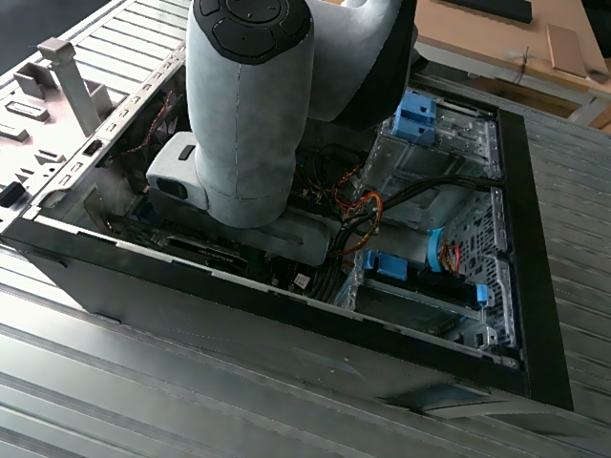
So how far away from us is the spot at 594,101 in this picture in mm? Format: JSON -> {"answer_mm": 1018}
Next, the distance between the spot at 281,284 and the spot at 557,66. I need it in mm. Format: JSON -> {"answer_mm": 1103}
distance camera the spot at 281,284
I need it in mm. Format: JSON -> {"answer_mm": 427}
If I'm looking through this camera, how far away is the spot at 526,141 in mm? Format: JSON -> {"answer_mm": 412}
Looking at this photo, what's the depth of the spot at 115,81 in mm? Format: JSON -> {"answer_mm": 605}
How far off is the spot at 557,66 from whoever took this picture in mm? Format: JSON -> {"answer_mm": 996}
I'd like to know the distance between the spot at 335,10 and the spot at 526,141. I need it in mm. Format: JSON -> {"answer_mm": 289}
What distance is there between the spot at 115,81 and the spot at 400,281 in mm? Format: JSON -> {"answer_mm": 605}
